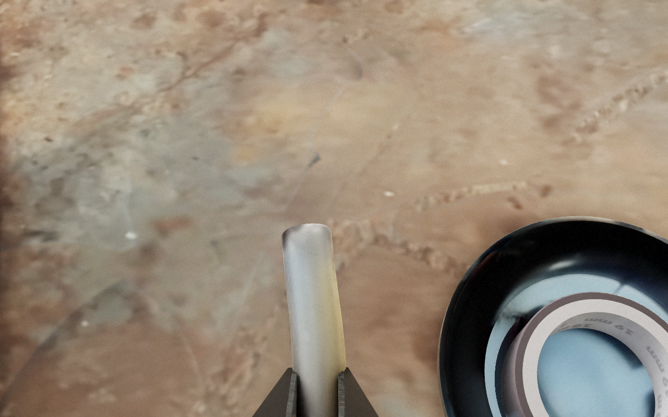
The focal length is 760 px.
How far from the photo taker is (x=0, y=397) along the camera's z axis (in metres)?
0.229

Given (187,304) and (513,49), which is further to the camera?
(513,49)

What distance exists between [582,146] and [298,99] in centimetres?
10.3

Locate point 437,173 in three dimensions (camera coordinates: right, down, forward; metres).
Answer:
(0.036, -0.012, 0.263)

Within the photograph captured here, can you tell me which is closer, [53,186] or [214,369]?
[214,369]

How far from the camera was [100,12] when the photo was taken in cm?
29.0

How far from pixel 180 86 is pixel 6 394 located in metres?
0.120

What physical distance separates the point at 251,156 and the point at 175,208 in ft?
0.105

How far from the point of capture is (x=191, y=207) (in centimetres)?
25.6

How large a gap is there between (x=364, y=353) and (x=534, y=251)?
6.2cm

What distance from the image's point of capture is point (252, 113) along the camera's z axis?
0.271 m

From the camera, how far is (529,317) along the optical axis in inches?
9.46

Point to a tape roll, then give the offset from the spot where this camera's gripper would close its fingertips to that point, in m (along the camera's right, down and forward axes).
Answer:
[649, 343], offset (0.098, 0.002, 0.048)

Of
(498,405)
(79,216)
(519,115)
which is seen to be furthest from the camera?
(519,115)

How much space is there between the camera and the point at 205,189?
0.259m

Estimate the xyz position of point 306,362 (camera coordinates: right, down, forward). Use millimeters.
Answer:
(-6, 34, 166)

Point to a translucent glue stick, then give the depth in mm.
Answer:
(307,303), 170 mm

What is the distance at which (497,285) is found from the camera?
0.233 metres

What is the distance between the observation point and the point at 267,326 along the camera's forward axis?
0.239 m
